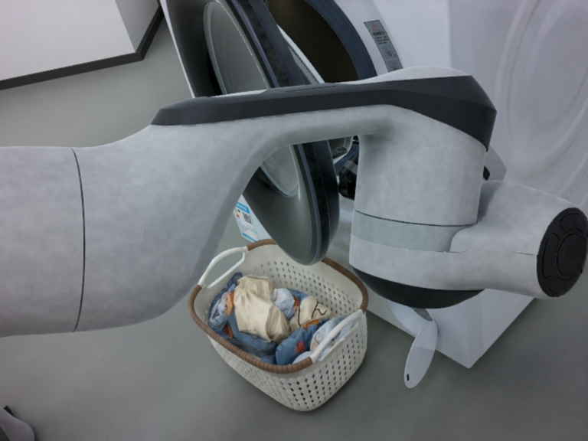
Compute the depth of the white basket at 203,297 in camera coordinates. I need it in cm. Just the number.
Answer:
111.3
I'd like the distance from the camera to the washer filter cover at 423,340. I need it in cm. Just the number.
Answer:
94.4
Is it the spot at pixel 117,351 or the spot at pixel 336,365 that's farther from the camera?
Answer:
spot at pixel 117,351
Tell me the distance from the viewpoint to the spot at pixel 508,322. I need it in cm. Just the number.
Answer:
103.6
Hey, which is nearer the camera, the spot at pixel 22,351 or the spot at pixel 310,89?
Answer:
spot at pixel 310,89
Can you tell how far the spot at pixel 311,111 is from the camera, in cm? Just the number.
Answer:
39.7
